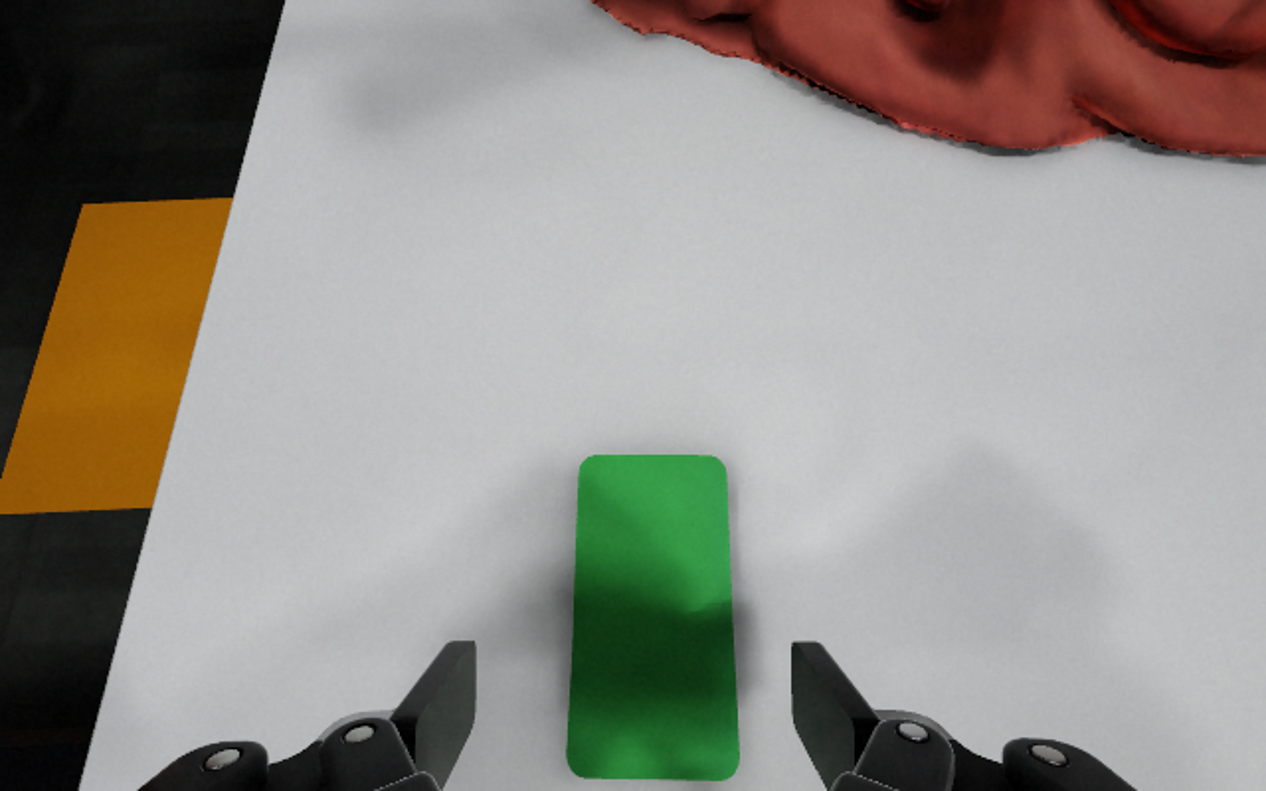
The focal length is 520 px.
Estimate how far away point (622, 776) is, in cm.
16.4
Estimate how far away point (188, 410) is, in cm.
22.3
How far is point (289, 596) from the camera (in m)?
0.201
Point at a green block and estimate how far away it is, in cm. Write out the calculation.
Position in the image: (661, 669)
Endpoints: (573, 617), (731, 617)
Apparent size = 731 - 573 = 158 px
Actual size: about 5.3 cm
Depth = focal length * actual size / apparent size = 520 * 5.3 / 158 = 17.4 cm
